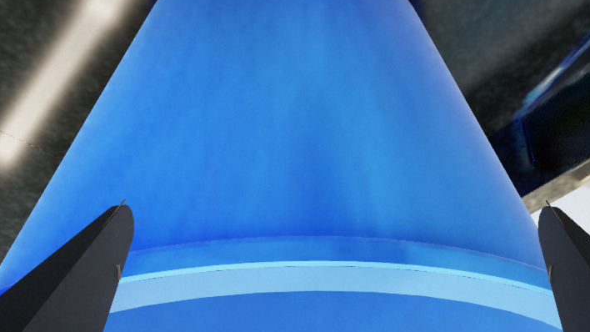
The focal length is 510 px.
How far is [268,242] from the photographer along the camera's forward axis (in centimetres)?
11.4

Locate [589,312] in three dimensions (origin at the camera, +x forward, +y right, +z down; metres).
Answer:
(0.066, 0.041, 0.020)

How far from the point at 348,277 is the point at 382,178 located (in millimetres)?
44

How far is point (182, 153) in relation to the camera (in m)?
0.162

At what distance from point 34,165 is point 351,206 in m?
0.394

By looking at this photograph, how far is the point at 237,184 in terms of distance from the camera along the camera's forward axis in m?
0.146

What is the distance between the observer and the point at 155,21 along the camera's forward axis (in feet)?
0.911

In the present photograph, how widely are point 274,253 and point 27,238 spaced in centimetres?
10.4

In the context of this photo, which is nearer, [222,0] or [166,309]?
[222,0]

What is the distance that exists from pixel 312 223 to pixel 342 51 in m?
0.099

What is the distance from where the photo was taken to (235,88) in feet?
0.609

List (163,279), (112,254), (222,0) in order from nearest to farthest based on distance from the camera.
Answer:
(112,254) < (163,279) < (222,0)

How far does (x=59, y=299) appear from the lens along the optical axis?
0.231ft

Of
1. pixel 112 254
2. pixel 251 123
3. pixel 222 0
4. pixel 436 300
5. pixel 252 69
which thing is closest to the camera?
pixel 112 254

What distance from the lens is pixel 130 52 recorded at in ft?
0.886

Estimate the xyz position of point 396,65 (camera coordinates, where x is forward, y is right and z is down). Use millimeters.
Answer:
(215, 43, -43)

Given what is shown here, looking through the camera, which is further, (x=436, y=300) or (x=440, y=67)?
(x=436, y=300)

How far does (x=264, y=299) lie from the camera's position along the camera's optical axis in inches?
15.32

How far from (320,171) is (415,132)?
0.047 meters

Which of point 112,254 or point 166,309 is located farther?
point 166,309

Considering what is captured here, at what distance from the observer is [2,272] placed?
0.171m

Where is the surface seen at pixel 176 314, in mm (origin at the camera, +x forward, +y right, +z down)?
(354, -80, 101)
